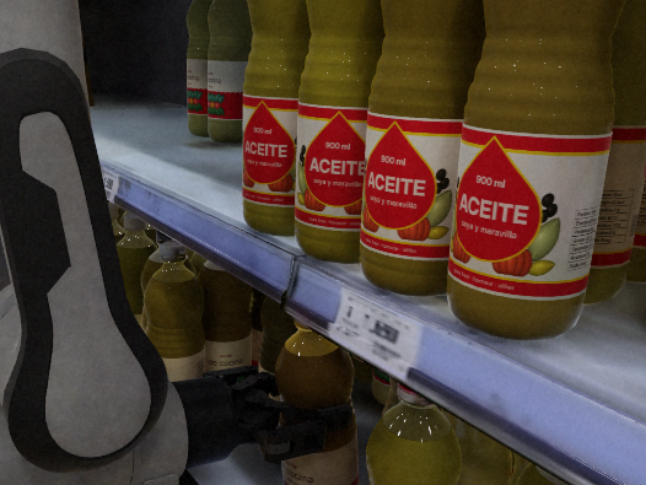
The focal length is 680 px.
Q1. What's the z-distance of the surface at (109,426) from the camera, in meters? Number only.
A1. 0.401

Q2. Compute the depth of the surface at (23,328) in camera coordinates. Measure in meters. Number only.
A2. 0.386

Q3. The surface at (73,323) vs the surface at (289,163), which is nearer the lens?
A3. surface at (73,323)

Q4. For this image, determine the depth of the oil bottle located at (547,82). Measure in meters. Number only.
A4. 0.341

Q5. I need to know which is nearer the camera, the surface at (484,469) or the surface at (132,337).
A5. surface at (132,337)

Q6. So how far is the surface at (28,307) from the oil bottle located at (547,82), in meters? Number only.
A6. 0.304

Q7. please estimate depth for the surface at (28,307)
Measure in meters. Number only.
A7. 0.380

